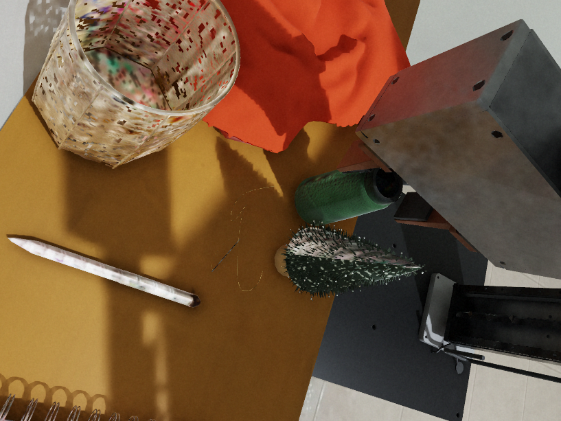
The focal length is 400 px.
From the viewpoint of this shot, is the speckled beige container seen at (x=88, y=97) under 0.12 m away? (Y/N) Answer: N
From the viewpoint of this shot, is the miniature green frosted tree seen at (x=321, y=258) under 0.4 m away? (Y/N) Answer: Y
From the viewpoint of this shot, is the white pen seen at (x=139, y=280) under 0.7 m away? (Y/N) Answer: Y
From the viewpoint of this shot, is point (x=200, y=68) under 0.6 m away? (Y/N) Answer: Y
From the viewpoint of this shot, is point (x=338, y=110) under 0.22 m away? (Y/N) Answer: N
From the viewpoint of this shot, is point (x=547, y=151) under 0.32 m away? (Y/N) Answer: Y
